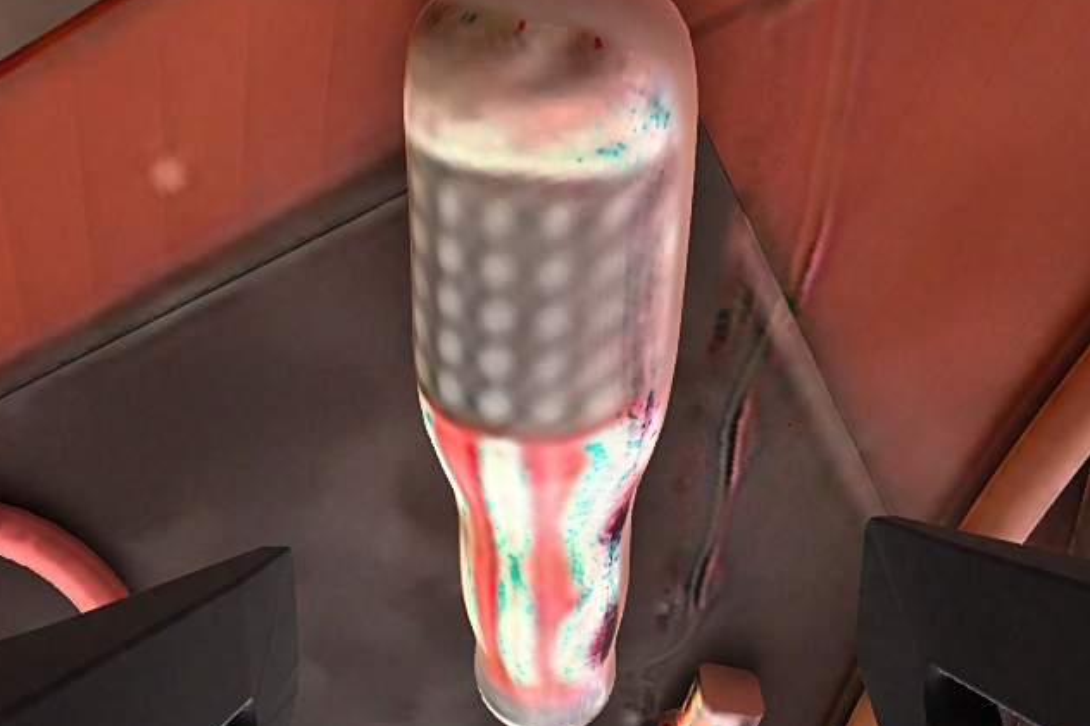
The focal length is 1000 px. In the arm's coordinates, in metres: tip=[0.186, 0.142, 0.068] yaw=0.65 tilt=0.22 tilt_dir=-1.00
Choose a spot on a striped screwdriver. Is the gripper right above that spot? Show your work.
Striped screwdriver: pixel (538, 375)
Spot straight below the gripper: (567, 418)
Gap right in the image: about -0.003 m
Gap up in the image: about 0.006 m
Image right, in the arm's axes = (cos(yaw), sin(yaw)) = (cos(0.65), sin(0.65)) = (0.796, 0.605)
Image up, in the arm's axes = (-sin(yaw), cos(yaw)) = (-0.605, 0.796)
Move = gap right * image right + gap up * image up = -0.003 * (0.796, 0.605) + 0.006 * (-0.605, 0.796) = (-0.006, 0.003) m
Goal = tip + move = (0.186, 0.142) + (-0.006, 0.003) = (0.180, 0.145) m
Length of the move = sqrt((-0.006)^2 + 0.003^2) = 0.007 m
Lined up (within 0.02 m)? 0.007 < 0.02, so yes
